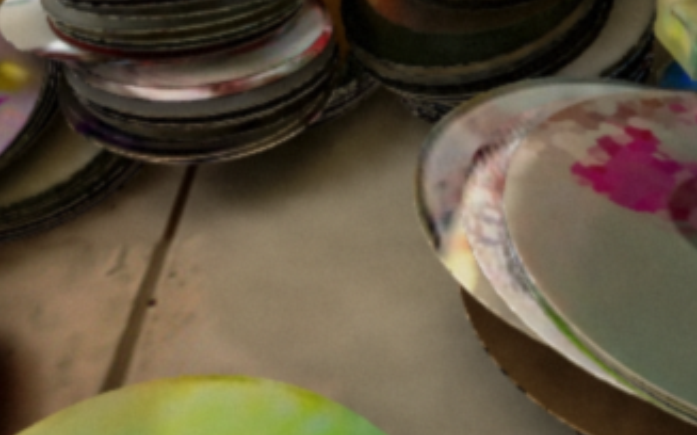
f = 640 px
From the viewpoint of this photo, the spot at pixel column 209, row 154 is 10.3 inches away.
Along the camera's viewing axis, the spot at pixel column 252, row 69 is 10.8 inches out.
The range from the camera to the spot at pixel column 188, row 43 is 10.7 inches.
